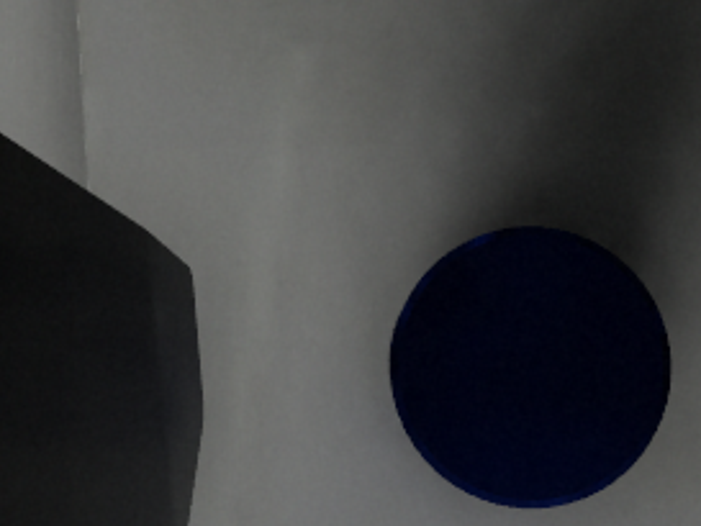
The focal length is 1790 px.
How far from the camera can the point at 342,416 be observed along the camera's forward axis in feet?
0.45

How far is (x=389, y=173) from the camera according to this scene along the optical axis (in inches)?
5.38

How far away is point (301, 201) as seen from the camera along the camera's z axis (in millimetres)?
137

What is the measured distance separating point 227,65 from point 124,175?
0.45 inches

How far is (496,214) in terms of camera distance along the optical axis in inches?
5.36

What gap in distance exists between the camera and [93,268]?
0.08 metres

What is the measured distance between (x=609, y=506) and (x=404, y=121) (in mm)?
33

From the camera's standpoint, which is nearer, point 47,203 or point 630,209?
point 47,203

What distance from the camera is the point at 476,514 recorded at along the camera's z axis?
0.14m

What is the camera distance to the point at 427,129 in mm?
137

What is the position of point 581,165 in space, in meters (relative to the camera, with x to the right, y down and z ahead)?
(0.018, -0.007, 0.136)

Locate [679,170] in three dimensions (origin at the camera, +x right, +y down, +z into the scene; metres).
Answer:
(0.025, -0.007, 0.136)

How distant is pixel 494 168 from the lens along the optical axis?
0.14m

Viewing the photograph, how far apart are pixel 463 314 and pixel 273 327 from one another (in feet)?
0.12
